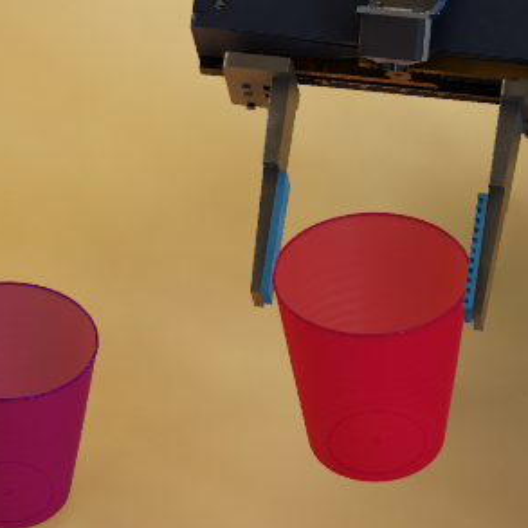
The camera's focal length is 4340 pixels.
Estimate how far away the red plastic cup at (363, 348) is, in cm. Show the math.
Physical span ≈ 10.1 cm
Opposite edges: (351, 479), (376, 212)
Span in pixels = √((376 - 351)² + (479 - 212)²) = 268 px
Distance from the camera = focal length · physical span / span in pixels = 4340 · 10.1 / 268 = 163.6 cm
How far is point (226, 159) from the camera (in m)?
1.992
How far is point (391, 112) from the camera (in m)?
2.026
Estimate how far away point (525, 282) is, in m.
1.935
